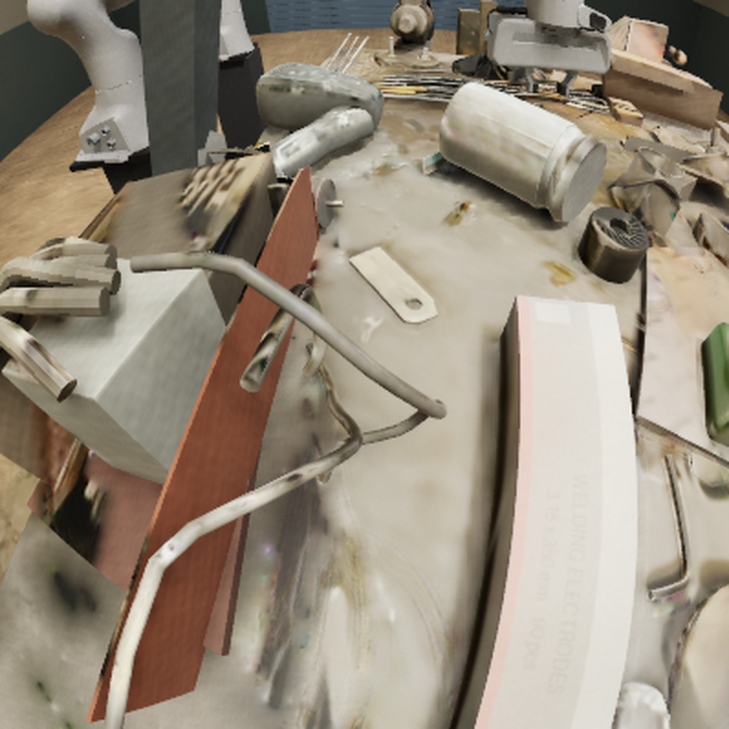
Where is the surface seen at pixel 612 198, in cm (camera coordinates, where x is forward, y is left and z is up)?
(47.5, -33.8, 21.0)

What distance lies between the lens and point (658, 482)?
27.5 centimetres

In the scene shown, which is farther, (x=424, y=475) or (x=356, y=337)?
(x=356, y=337)

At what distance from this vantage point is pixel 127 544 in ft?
0.764

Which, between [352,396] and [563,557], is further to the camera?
[352,396]

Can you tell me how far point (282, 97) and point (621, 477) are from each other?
0.584m

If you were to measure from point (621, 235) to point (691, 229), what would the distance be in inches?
8.03

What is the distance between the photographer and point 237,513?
0.519ft

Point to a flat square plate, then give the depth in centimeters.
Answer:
(667, 389), 30.8 centimeters

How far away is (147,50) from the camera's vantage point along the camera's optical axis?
28.3 centimetres

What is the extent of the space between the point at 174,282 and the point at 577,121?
743mm

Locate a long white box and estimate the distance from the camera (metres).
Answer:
[576, 358], 0.268 metres

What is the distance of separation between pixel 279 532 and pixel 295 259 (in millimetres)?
205

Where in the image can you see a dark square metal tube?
(189, 8)

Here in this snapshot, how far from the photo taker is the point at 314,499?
278 mm

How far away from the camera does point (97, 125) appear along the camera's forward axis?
23.45 inches

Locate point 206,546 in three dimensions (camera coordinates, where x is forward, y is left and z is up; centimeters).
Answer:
(20.3, 8.2, -9.9)

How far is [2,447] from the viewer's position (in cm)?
19.6

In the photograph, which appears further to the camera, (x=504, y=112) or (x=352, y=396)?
(x=504, y=112)

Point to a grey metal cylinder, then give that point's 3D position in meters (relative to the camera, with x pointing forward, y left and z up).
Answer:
(504, 121), at (0.389, -0.158, 0.253)

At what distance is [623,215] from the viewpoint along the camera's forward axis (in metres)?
0.378
